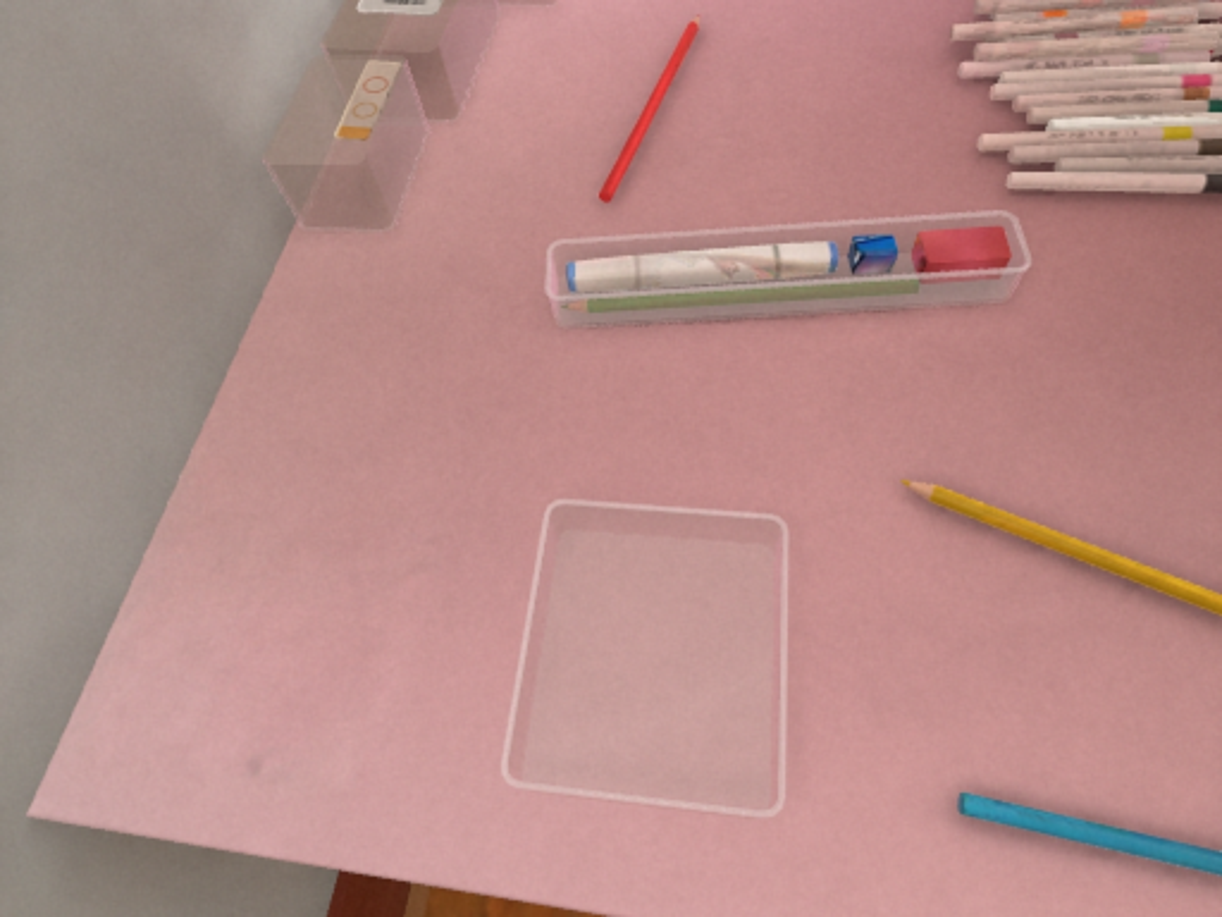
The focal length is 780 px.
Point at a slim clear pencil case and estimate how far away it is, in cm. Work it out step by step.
Pixel: (815, 299)
Opposite edges: (544, 286), (1030, 254)
Span in the image = √((1030 − 544)² + (286 − 254)²) = 487 px
True span ≈ 23.3 cm
Depth = focal length × true span / span in the image = 780 × 23.3 / 487 = 37.3 cm
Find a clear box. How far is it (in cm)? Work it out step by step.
Pixel: (368, 127)
Opposite edges: (314, 231), (379, 55)
Span in the image = √((379 − 314)² + (231 − 55)²) = 188 px
True span ≈ 10.3 cm
Depth = focal length × true span / span in the image = 780 × 10.3 / 188 = 42.7 cm
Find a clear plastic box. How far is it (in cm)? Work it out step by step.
Pixel: (679, 717)
Opposite edges: (641, 806), (664, 506)
Span in the image = √((664 − 641)² + (806 − 506)²) = 301 px
True span ≈ 10.9 cm
Depth = focal length × true span / span in the image = 780 × 10.9 / 301 = 28.2 cm
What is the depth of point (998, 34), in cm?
44.8
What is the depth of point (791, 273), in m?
0.378
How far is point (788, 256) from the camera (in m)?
0.373
